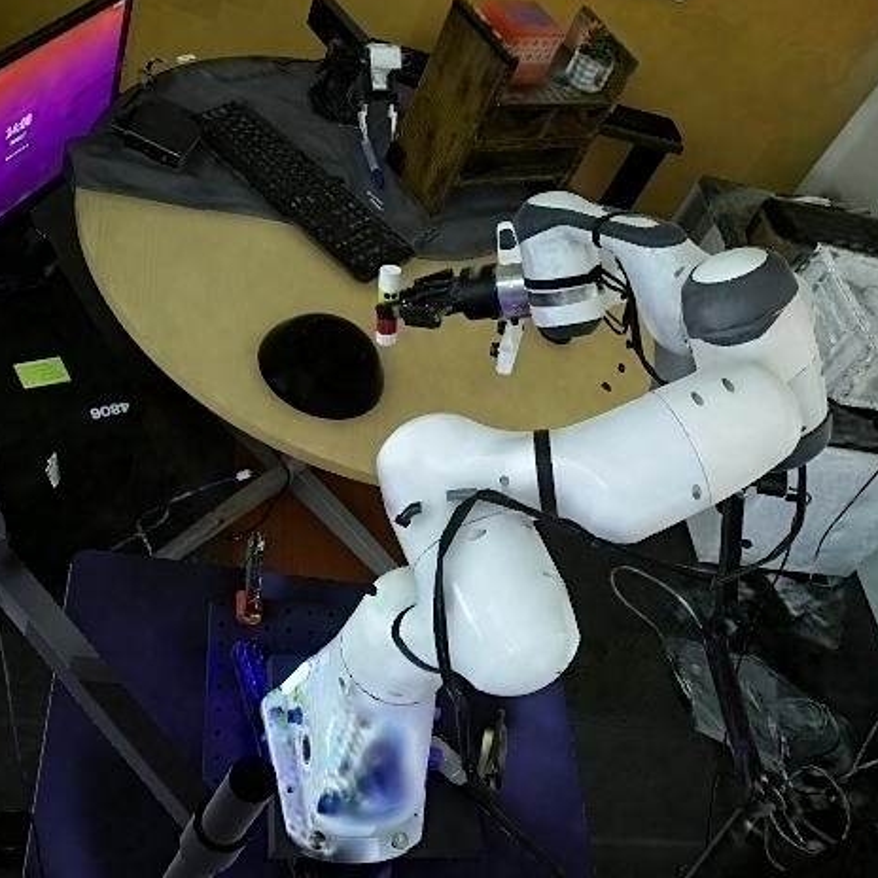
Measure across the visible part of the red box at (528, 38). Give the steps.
True span ≈ 13.9 cm
Edges: (513, 0), (544, 76)
Span in pixels = √((544 − 513)² + (76 − 0)²) = 82 px
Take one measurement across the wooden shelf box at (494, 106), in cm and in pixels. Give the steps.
True span ≈ 35.3 cm
Edges: (422, 76), (589, 146)
Span in pixels = √((589 − 422)² + (146 − 76)²) = 181 px
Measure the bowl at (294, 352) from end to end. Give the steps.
True span ≈ 19.4 cm
Edges: (264, 335), (382, 394)
Span in pixels = √((382 − 264)² + (394 − 335)²) = 132 px
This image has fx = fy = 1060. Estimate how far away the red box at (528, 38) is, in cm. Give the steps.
Depth = focal length × true span ÷ span in pixels = 1060 × 13.9 ÷ 82 = 179.7 cm
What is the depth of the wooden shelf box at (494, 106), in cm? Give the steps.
Depth = focal length × true span ÷ span in pixels = 1060 × 35.3 ÷ 181 = 206.7 cm
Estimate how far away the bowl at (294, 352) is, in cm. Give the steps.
Depth = focal length × true span ÷ span in pixels = 1060 × 19.4 ÷ 132 = 155.8 cm
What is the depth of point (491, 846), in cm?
115.6
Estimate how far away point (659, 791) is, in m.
2.245
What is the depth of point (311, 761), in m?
1.028
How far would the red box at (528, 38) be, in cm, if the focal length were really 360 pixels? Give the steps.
Depth = focal length × true span ÷ span in pixels = 360 × 13.9 ÷ 82 = 61.0 cm
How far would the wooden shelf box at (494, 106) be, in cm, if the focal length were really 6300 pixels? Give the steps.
Depth = focal length × true span ÷ span in pixels = 6300 × 35.3 ÷ 181 = 1228.7 cm
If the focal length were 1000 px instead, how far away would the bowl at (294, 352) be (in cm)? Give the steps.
Depth = focal length × true span ÷ span in pixels = 1000 × 19.4 ÷ 132 = 147.0 cm
